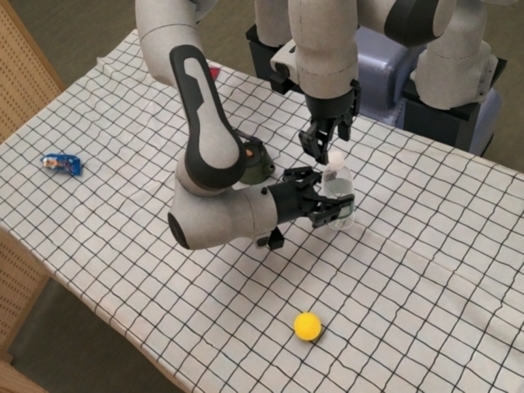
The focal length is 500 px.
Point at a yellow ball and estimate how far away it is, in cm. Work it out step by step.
Location: (308, 323)
Opposite edges: (307, 312), (307, 340)
Apparent size = 340 - 312 = 28 px
Physical size ~ 5.0 cm
Depth = focal length * physical size / apparent size = 500 * 5.0 / 28 = 89.3 cm
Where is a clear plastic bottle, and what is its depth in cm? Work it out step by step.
Location: (331, 187)
Opposite edges: (321, 183), (353, 180)
Apparent size = sqrt((353 - 321)**2 + (183 - 180)**2) = 32 px
Physical size ~ 6.0 cm
Depth = focal length * physical size / apparent size = 500 * 6.0 / 32 = 93.8 cm
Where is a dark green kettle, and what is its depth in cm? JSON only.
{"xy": [251, 177], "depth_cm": 115.7}
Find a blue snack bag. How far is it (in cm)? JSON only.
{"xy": [65, 161], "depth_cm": 126.9}
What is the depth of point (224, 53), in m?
2.604
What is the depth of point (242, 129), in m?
1.274
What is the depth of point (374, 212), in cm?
108.0
